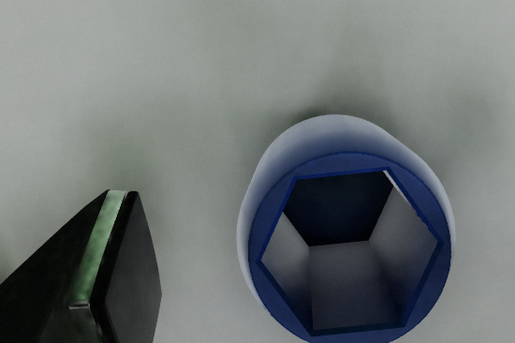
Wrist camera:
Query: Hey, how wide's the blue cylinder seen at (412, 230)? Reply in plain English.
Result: Best guess: 40 millimeters.
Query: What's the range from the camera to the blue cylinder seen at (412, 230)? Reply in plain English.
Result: 116 millimeters or so.
